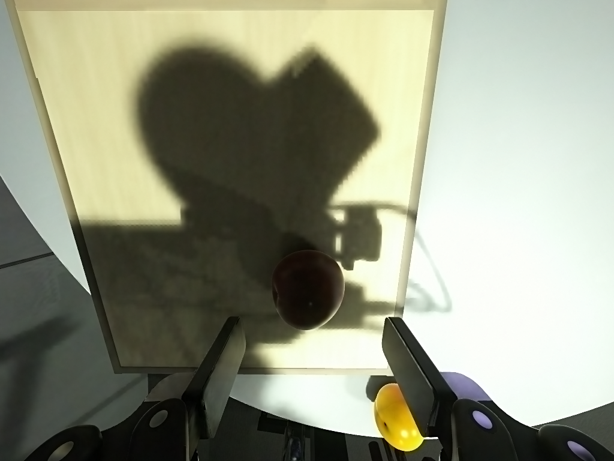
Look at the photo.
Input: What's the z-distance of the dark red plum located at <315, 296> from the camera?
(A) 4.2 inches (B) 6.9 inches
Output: A
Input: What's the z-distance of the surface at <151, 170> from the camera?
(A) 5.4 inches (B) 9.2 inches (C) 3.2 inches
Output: A
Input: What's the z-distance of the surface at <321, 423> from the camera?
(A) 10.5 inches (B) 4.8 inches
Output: A
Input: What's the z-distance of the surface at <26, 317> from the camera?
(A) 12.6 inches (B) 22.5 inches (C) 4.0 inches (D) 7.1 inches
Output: B
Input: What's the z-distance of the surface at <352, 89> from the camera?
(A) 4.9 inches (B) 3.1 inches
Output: A
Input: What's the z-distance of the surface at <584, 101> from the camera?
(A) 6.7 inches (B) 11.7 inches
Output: A
